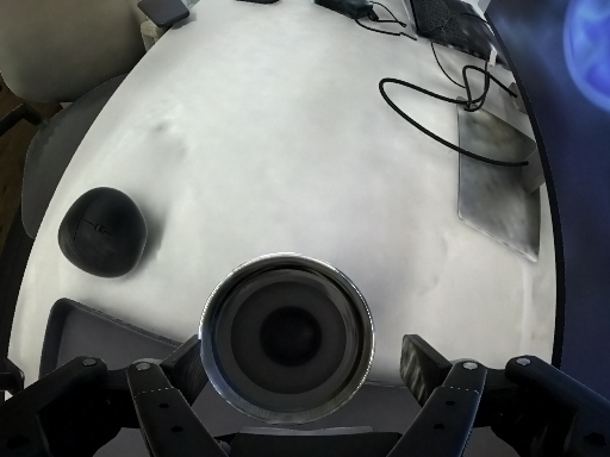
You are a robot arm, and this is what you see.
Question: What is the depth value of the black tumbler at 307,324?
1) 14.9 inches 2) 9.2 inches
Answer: 2

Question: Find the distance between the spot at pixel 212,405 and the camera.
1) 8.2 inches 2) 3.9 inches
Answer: 1

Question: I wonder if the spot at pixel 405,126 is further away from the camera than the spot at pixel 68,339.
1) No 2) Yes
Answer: 2

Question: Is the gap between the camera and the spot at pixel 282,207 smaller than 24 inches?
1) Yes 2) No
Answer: 1

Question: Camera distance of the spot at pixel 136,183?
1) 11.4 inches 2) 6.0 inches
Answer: 1

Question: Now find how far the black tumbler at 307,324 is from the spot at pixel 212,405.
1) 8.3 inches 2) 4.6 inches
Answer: 2

